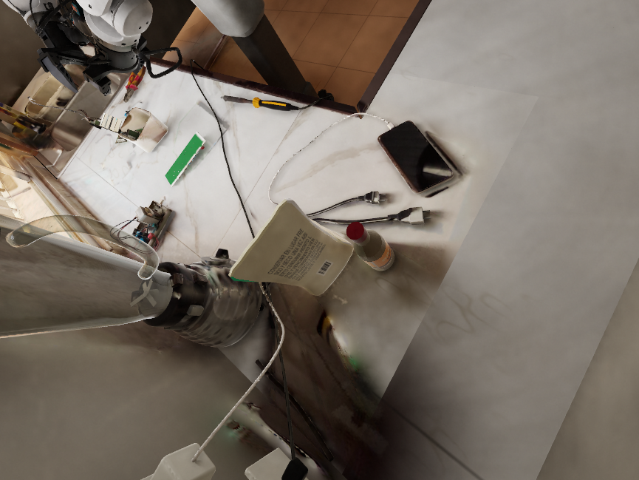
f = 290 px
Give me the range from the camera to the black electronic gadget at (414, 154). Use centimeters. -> 54.5 centimetres
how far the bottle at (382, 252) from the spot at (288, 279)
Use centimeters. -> 15.0 centimetres
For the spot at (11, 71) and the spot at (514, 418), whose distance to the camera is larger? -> The spot at (11, 71)
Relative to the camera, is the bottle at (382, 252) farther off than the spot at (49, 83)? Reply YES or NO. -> NO
